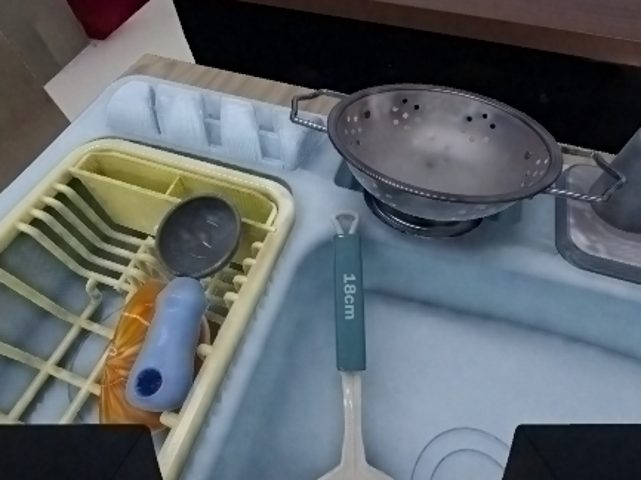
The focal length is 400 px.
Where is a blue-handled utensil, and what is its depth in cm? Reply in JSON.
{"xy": [218, 234], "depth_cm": 18.4}
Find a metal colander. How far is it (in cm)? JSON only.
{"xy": [447, 168], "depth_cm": 20.6}
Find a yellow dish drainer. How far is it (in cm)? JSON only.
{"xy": [114, 166], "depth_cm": 21.6}
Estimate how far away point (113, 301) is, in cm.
22.5
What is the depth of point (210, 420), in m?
0.141
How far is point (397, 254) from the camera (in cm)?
19.3
